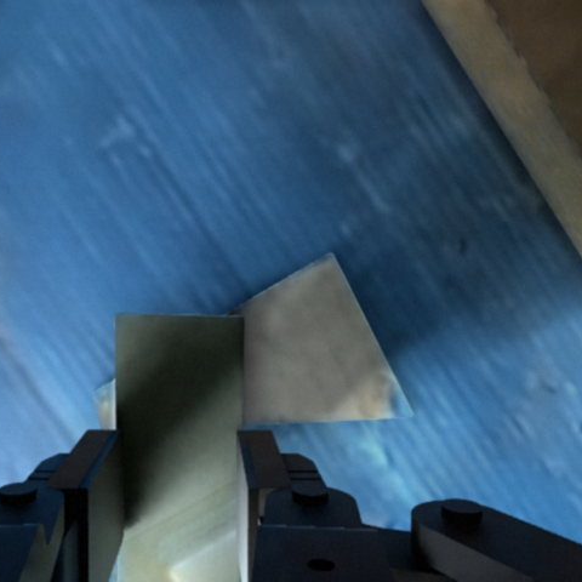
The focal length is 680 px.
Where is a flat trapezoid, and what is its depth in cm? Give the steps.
Position in the image: (338, 352)
Opposite edges: (264, 291), (329, 421)
Apparent size = sqrt((329 - 264)**2 + (421 - 291)**2) = 145 px
True size ~ 3.4 cm
Distance from the camera = focal length * true size / apparent size = 680 * 3.4 / 145 = 15.9 cm
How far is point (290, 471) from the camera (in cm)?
11.9
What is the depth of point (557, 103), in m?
0.135
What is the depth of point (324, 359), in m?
0.160
